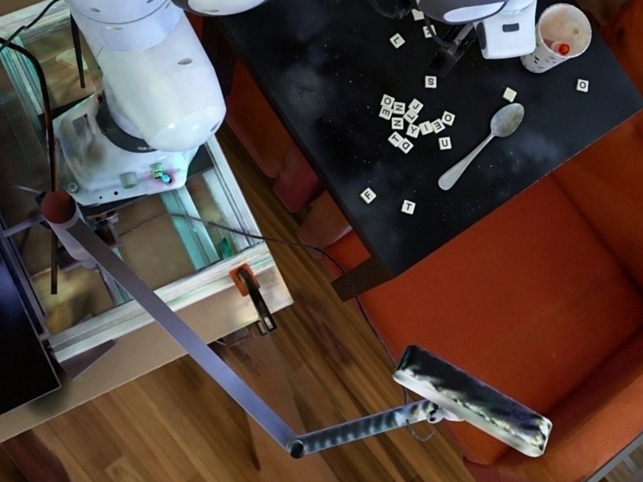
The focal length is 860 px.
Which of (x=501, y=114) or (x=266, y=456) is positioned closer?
(x=501, y=114)

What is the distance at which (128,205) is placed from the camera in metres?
1.301

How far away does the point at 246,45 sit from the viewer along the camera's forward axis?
1.370m

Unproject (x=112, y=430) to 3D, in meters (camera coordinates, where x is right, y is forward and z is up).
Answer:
(-0.514, 2.103, -0.466)

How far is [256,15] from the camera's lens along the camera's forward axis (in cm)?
138.1

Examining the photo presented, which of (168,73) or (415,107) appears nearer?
(168,73)

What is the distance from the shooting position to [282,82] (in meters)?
1.370

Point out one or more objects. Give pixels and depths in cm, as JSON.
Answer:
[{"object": "silver spoon", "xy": [510, 120], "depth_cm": 141.7}]

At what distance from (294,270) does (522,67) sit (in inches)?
38.04

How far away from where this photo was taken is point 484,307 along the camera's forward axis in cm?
182.0

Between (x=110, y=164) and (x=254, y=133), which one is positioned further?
(x=254, y=133)

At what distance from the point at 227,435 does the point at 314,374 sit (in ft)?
0.879

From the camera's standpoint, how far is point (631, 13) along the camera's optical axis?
1595 mm

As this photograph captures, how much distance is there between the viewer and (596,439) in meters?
1.581

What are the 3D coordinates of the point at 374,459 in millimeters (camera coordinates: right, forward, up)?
(135, 2185, -562)

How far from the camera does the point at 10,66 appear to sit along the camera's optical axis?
1269 mm

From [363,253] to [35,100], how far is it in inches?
30.43

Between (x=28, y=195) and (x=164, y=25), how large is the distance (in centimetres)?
57.8
